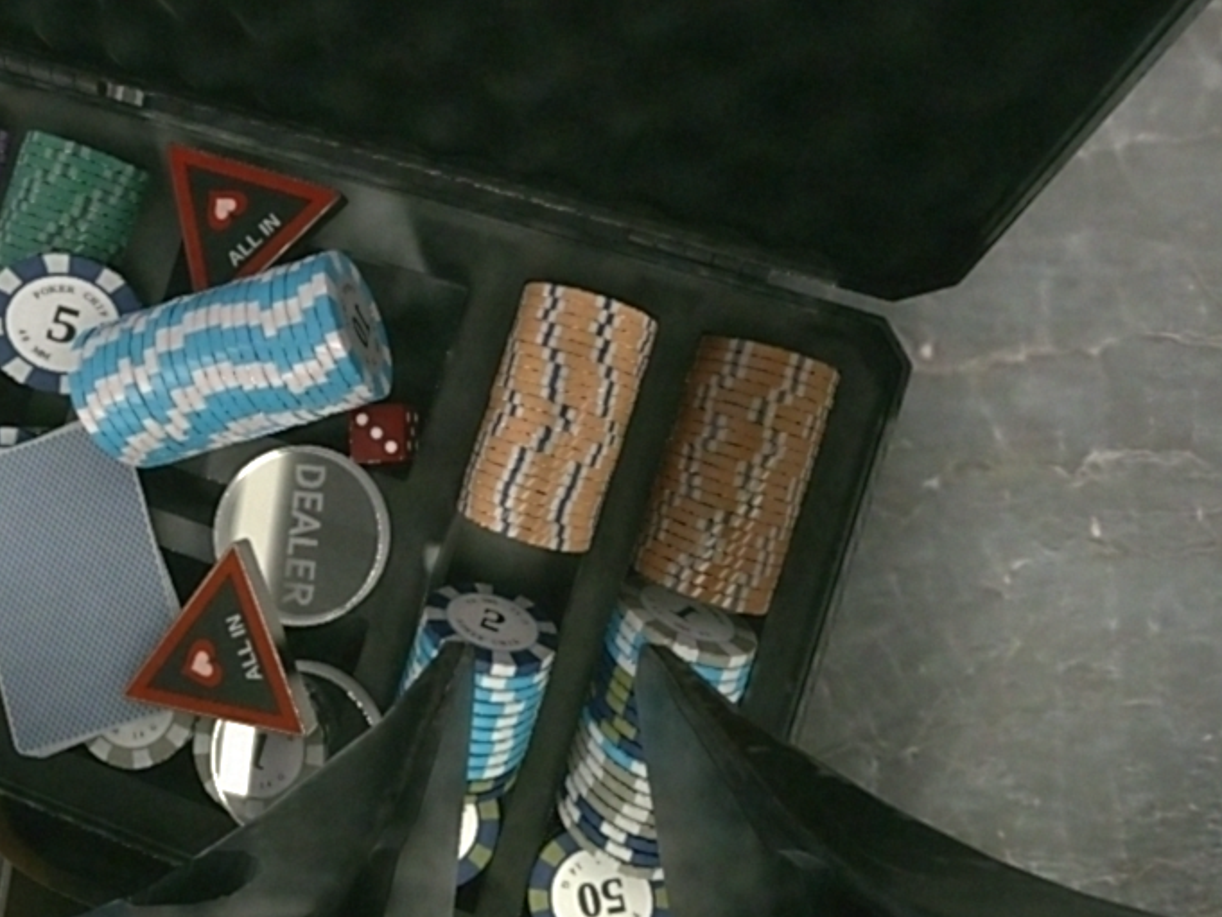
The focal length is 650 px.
Q: width of the round dealer button at (307, 490)?
A: Around 2.0 inches, I'd say.
Q: I'm wondering how far the round dealer button at (307, 490) is from the red die at (401, 426).
A: Close to 1.3 inches.
